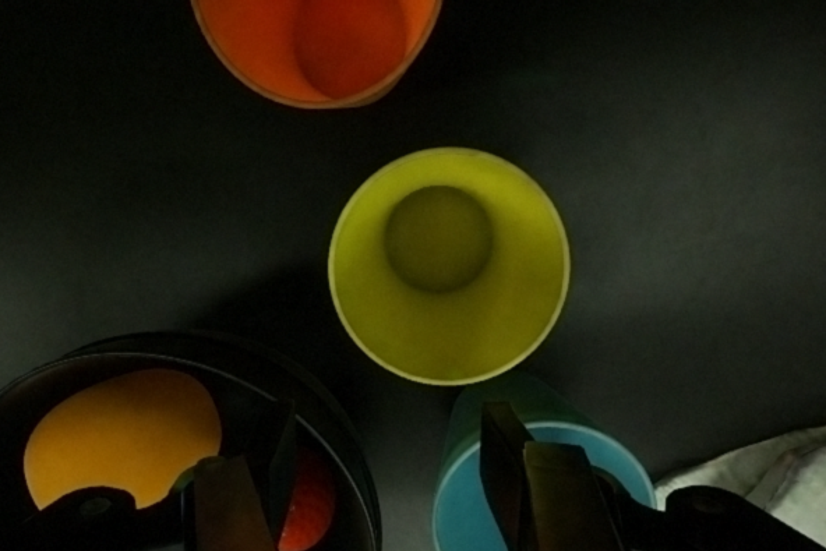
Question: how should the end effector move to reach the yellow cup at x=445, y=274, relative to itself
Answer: right by 0.032 meters, up by 0.025 meters, forward by 0.120 meters

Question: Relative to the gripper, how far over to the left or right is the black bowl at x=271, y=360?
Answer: left by 0.043 meters

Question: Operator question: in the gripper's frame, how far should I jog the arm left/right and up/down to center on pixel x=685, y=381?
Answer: right by 0.149 meters, down by 0.027 meters

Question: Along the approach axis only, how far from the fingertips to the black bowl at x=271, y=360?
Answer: 0.066 meters

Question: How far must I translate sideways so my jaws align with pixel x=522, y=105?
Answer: right by 0.064 meters

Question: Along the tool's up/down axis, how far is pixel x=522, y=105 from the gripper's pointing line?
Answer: up by 0.101 meters

